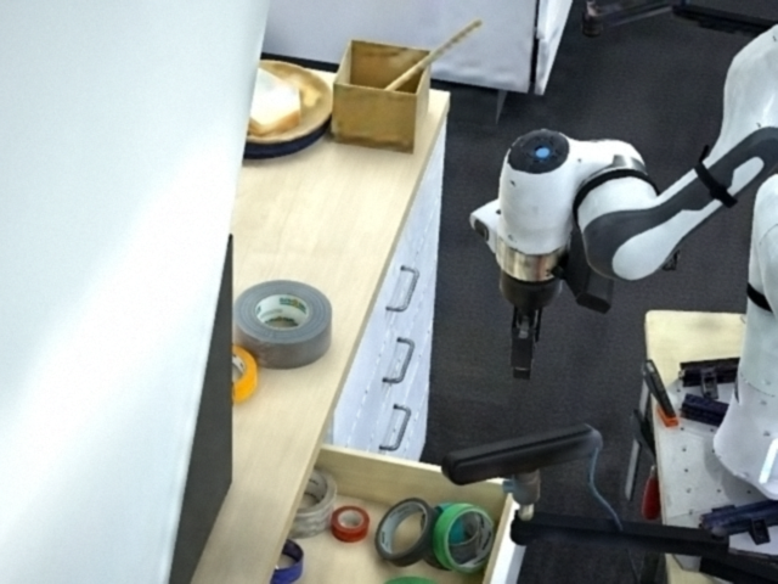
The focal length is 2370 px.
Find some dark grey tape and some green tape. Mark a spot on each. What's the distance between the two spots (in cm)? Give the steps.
Dark grey tape: at (385, 538), depth ≈ 324.9 cm
Green tape: at (481, 556), depth ≈ 322.5 cm
Gap across the image ≈ 13.2 cm
Depth gap = 324.9 - 322.5 = 2.4 cm
Straight-line distance = √(gap across the image² + depth gap²) = √(13.2² + 2.4²) = 13.4 cm
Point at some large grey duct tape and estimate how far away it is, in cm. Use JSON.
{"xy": [309, 320], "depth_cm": 331.4}
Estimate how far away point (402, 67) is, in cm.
377.7
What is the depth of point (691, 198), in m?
2.67
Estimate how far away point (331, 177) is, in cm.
366.4
